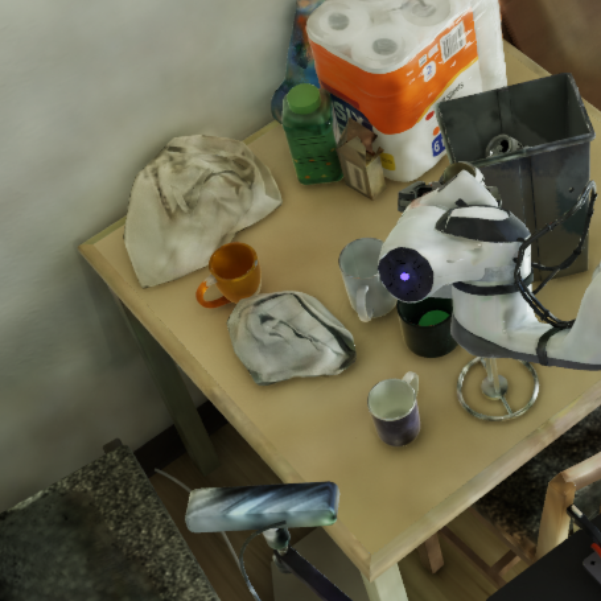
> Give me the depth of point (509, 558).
9.5 feet
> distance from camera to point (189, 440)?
10.7 feet
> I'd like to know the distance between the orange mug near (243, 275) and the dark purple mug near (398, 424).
1.3 feet
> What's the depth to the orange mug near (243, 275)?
8.5 feet
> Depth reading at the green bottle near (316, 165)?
9.0 feet
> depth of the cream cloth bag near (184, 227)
8.9 feet
